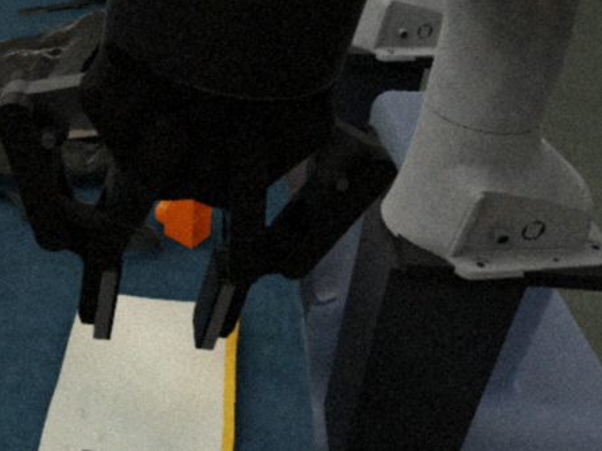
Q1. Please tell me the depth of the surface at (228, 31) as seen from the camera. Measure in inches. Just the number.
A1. 7.1

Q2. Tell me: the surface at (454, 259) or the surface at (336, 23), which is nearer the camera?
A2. surface at (336, 23)

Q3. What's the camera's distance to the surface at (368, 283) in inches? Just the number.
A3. 33.3

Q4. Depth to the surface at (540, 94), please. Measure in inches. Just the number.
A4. 26.2

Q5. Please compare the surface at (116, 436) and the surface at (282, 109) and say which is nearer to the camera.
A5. surface at (282, 109)

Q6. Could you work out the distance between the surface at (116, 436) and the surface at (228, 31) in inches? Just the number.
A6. 16.8

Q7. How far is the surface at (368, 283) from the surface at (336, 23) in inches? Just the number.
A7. 26.3

